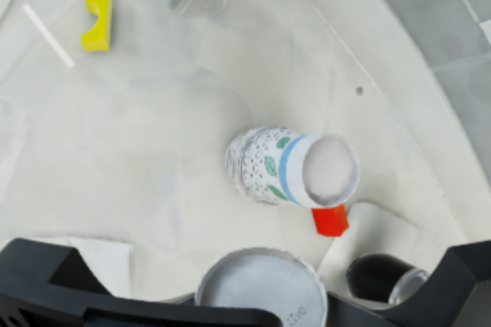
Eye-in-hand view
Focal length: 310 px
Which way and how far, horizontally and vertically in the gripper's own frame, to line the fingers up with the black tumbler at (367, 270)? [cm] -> right: 14.2; down: 17.3
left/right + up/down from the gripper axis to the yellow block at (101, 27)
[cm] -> left: 17.7; up: 14.0
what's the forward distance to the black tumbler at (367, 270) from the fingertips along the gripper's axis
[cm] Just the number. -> 18.4
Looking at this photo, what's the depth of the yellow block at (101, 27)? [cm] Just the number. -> 29.2
